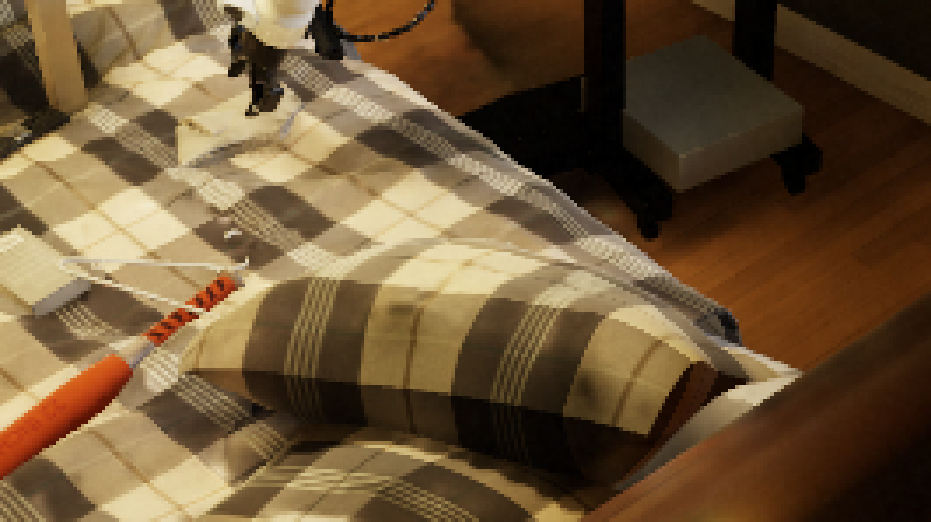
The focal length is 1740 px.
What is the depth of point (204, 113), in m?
2.836
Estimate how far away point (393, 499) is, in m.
1.990
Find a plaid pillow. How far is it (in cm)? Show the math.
Pixel: (428, 355)
Edges: (248, 300), (717, 397)
Size in the image = sqrt((717 - 248)^2 + (397 - 300)^2) = 479 px
True size ≈ 59.6 cm
Depth = focal length * true size / size in the image = 1740 * 59.6 / 479 = 216.5 cm
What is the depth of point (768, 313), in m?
3.431
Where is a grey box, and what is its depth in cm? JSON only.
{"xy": [40, 282], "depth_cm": 253.3}
